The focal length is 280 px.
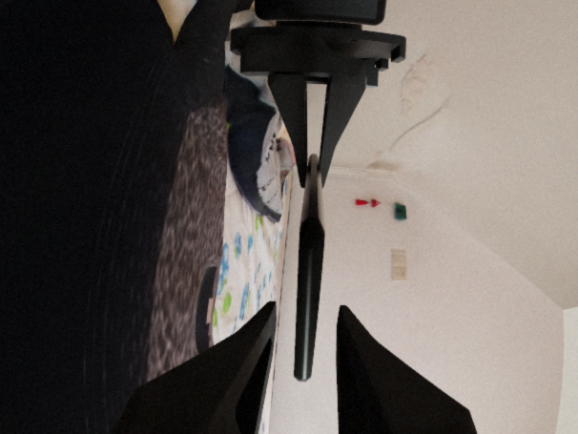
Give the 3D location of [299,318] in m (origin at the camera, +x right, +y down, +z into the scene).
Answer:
(0.004, 0.039, 0.103)

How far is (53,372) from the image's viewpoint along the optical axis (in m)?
0.101

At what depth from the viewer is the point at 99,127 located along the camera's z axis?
0.145 metres

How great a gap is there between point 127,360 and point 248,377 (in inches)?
6.87

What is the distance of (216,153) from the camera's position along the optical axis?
0.373m

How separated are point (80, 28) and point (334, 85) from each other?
0.508 feet

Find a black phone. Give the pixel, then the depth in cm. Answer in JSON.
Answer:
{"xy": [308, 287], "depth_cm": 9.6}

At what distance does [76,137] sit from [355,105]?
0.535ft

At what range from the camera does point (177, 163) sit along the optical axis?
26.4 centimetres

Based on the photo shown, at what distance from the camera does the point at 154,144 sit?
0.215 meters

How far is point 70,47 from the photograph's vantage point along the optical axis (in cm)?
10.1

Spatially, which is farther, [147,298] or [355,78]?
[147,298]

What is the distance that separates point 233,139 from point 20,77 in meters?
0.411

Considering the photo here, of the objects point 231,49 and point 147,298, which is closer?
point 231,49

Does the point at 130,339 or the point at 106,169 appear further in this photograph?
the point at 130,339

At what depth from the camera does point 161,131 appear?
224mm

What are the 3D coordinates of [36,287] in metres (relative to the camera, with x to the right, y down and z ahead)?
(-0.131, 0.037, 0.100)

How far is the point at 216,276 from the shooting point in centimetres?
42.2
